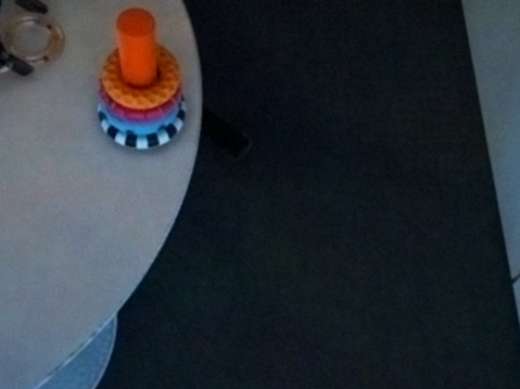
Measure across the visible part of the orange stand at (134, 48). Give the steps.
True span ≈ 3.9 cm
Edges: (119, 49), (156, 47)
Apparent span = √((156 - 119)² + (49 - 47)²) = 37 px
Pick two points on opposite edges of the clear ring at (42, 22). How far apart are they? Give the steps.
True span ≈ 8.2 cm
Edges: (5, 21), (60, 53)
Apparent span = √((60 - 5)² + (53 - 21)²) = 64 px
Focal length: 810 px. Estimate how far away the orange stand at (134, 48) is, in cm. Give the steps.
Depth = focal length × true span / apparent span = 810 × 3.9 / 37 = 85.4 cm
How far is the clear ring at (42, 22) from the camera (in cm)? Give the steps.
Depth = focal length × true span / apparent span = 810 × 8.2 / 64 = 103.8 cm
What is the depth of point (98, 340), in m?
1.905
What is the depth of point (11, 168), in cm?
96.4
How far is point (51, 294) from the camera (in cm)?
90.1
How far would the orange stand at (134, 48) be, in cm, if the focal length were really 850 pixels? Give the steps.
Depth = focal length × true span / apparent span = 850 × 3.9 / 37 = 89.6 cm
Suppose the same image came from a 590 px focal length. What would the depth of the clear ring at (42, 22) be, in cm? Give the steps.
Depth = focal length × true span / apparent span = 590 × 8.2 / 64 = 75.6 cm
